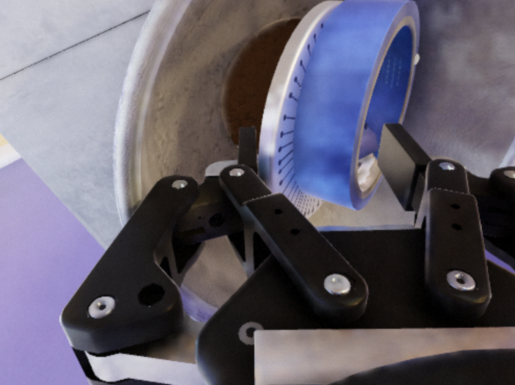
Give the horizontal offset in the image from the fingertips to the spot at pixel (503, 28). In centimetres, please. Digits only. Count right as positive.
8.6
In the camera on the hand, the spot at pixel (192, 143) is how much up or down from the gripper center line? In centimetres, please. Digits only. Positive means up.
-0.5
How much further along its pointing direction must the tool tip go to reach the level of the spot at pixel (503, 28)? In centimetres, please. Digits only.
2.5
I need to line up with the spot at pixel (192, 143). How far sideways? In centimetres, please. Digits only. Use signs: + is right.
-5.9
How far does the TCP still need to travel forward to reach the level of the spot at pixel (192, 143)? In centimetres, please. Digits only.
0.9
